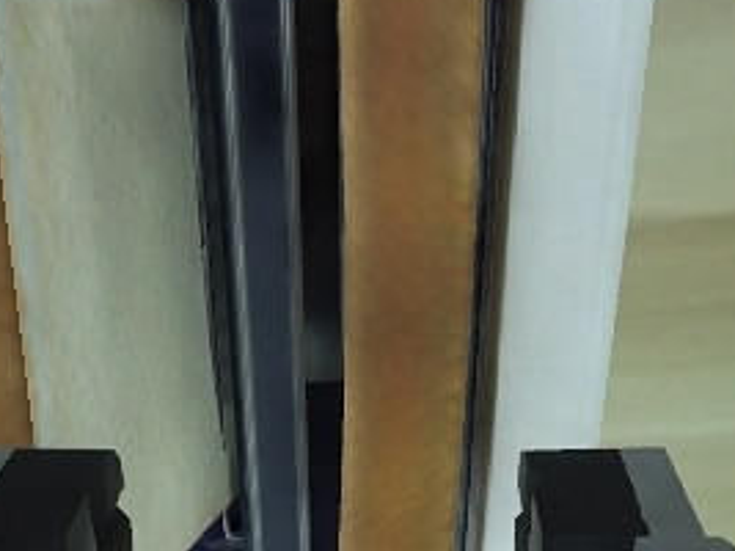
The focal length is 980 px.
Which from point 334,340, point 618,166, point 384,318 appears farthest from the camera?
point 334,340

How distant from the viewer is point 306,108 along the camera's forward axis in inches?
10.74

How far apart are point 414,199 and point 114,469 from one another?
0.167 feet

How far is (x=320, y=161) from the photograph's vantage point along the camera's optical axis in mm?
278

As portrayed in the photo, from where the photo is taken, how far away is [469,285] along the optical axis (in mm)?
132

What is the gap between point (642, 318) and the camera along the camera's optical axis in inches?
13.57

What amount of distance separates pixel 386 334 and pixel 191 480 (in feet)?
0.245

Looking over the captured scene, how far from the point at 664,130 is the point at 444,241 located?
0.213m

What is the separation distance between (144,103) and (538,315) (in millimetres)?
74

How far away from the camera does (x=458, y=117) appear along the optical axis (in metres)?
0.123

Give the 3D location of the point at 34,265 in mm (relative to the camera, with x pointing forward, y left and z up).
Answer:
(137, 46, 1)

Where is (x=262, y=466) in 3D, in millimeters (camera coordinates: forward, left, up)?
(189, 20, -37)

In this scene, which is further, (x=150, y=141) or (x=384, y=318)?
(x=150, y=141)

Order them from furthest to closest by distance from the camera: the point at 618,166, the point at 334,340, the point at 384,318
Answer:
the point at 334,340
the point at 618,166
the point at 384,318

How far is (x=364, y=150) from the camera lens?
12.4 centimetres

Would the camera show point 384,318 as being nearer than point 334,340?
Yes

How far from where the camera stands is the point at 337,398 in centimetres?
28.6

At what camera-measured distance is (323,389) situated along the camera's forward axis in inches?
11.45

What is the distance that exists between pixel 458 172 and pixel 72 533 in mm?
65

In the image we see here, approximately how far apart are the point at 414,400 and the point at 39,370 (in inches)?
2.09

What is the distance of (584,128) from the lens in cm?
15.5

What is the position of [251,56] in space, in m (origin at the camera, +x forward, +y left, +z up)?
(0.160, 0.018, 0.034)
